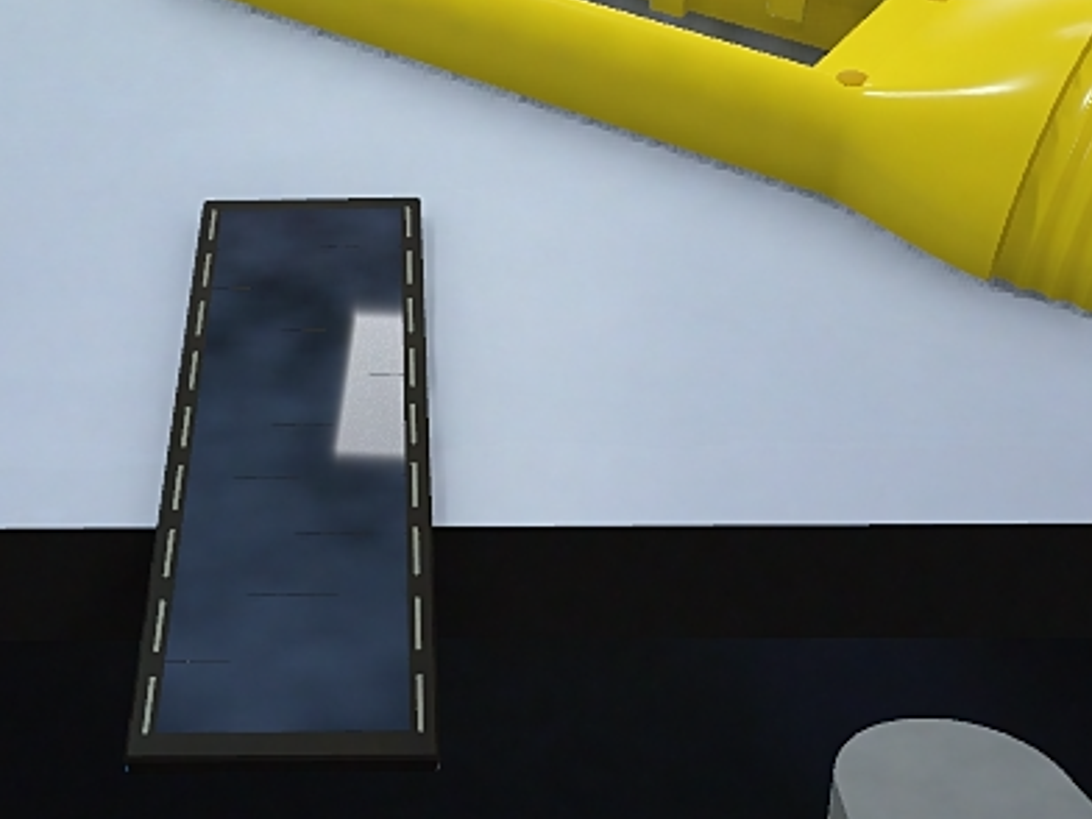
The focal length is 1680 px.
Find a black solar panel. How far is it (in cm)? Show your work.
Position in the image: (299, 525)
Edge pixels: (162, 486), (431, 486)
Apparent size = 431 - 162 = 269 px
True size ≈ 3.0 cm
Distance = focal length * true size / apparent size = 1680 * 3.0 / 269 = 18.7 cm
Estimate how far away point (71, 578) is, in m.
0.190
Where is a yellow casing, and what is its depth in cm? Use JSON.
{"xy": [995, 162], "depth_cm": 20.8}
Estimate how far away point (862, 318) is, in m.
0.209
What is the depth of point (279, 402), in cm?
19.5
